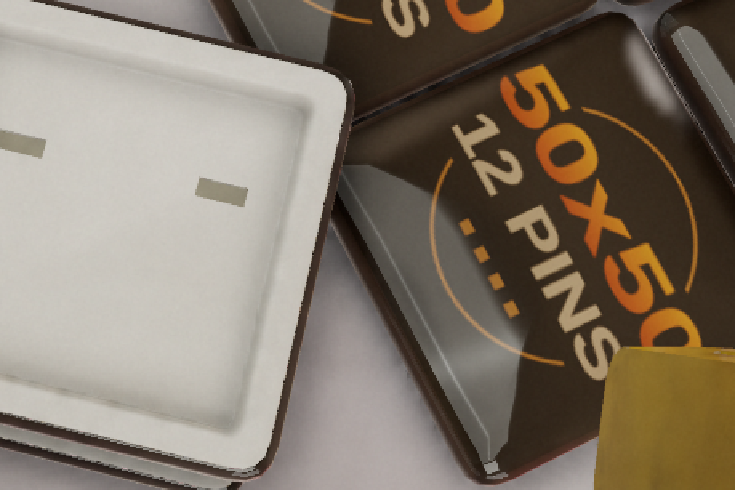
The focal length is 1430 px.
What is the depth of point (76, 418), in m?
0.160
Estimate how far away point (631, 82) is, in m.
0.192
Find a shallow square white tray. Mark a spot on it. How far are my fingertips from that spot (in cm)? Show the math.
Where the fingertips would meet: pixel (185, 427), depth ~ 11.0 cm
Shallow square white tray: pixel (124, 232), depth ~ 16.8 cm
Forward = object depth - fingertip depth = 16.8 - 11.0 = 5.8 cm
Right of the fingertips ~ -0.6 cm
Down from the fingertips ~ -1.6 cm
Straight-line distance = sqrt(forward**2 + right**2 + down**2) = sqrt(5.8**2 + (-0.6)**2 + (-1.6)**2) = 6.0 cm
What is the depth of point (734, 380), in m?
0.087
